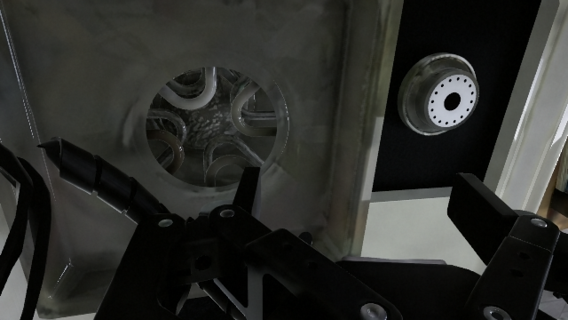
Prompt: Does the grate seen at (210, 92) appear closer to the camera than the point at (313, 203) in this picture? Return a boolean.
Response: True

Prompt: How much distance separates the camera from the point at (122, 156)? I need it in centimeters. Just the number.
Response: 21.6

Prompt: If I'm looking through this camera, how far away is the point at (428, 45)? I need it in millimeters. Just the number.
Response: 349

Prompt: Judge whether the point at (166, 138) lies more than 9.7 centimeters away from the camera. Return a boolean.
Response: True

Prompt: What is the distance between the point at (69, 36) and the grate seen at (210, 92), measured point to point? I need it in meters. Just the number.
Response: 0.078

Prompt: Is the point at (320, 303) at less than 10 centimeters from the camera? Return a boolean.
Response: True

